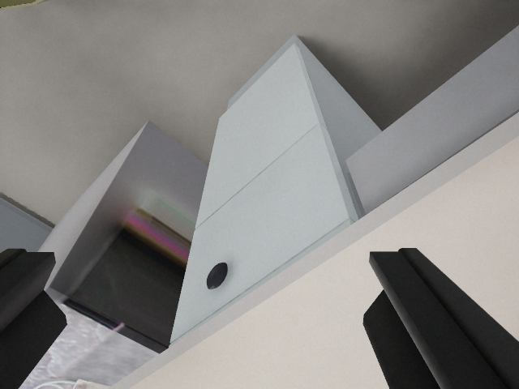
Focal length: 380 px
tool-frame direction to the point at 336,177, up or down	down
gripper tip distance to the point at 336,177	243 millimetres
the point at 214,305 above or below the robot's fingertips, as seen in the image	below
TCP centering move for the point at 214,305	31 millimetres left, then 157 millimetres down
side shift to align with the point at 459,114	159 millimetres right
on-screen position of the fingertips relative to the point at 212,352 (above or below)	above
